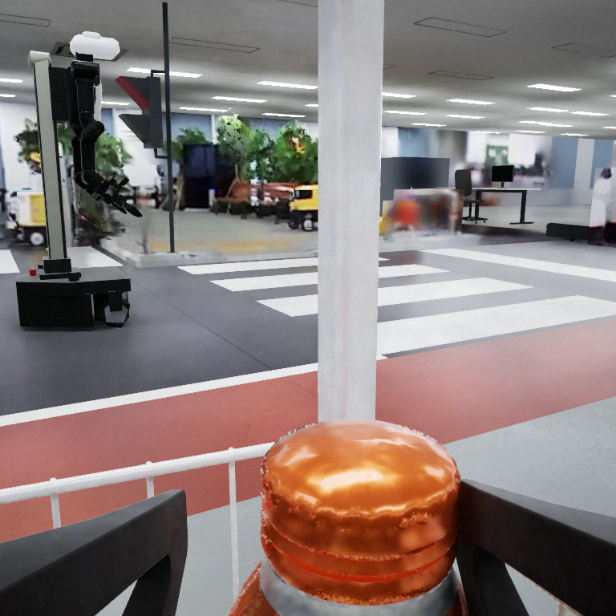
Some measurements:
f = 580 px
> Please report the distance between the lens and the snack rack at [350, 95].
167 mm
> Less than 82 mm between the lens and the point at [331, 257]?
nope
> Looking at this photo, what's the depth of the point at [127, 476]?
163 mm
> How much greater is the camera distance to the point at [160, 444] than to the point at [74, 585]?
1775 mm
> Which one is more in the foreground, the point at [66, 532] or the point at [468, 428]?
the point at [66, 532]
